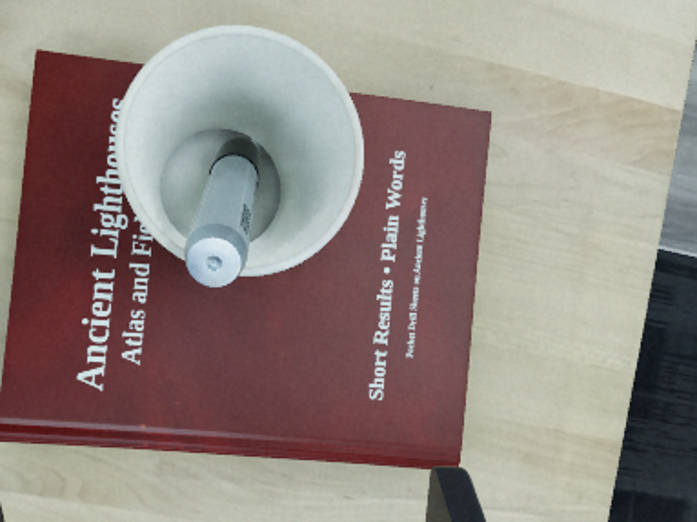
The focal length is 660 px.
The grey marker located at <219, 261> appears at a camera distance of 8.1 inches.
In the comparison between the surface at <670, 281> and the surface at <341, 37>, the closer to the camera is the surface at <341, 37>.
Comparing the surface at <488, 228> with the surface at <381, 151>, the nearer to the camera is the surface at <381, 151>.
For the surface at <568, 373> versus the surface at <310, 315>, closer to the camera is the surface at <310, 315>.
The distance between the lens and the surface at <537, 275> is 16.7 inches.
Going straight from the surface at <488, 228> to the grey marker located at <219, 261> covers 9.7 inches.
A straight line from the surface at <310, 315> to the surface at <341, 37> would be 6.6 inches long.
